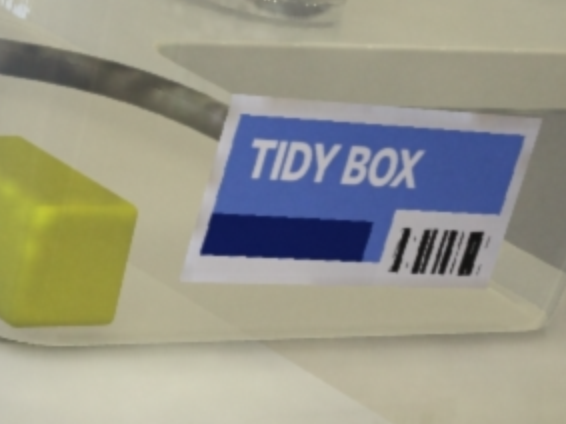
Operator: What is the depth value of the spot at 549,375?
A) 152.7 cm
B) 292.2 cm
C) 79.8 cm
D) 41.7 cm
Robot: C)
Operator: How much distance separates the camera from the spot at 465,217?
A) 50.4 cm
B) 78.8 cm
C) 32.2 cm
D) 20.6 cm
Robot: B)
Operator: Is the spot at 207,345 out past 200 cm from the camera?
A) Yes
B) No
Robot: B)
